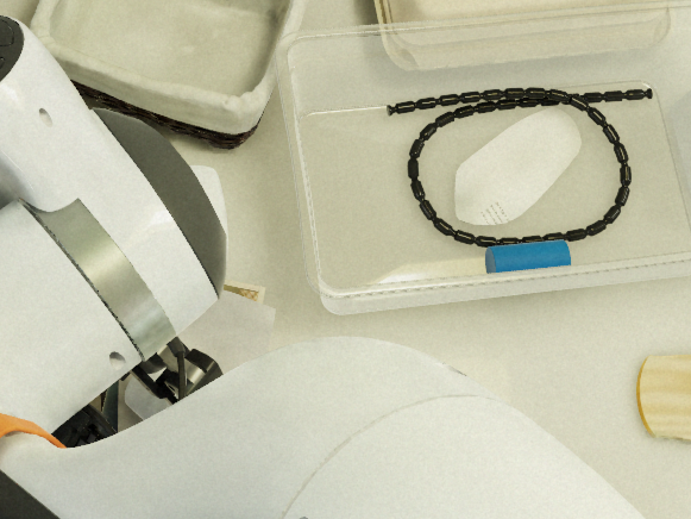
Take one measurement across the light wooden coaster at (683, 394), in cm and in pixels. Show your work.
Physical size ~ 6.6 cm
Opposite edges: (684, 354), (684, 441)
Size in the image = 441 - 354 = 87 px
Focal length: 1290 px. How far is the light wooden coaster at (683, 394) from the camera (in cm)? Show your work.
Distance = focal length * physical size / size in the image = 1290 * 6.6 / 87 = 97.9 cm
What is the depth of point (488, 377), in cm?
97.6
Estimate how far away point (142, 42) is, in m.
1.042
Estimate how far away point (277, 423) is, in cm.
38.2
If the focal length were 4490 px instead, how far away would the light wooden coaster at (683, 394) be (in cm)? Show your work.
Distance = focal length * physical size / size in the image = 4490 * 6.6 / 87 = 340.6 cm
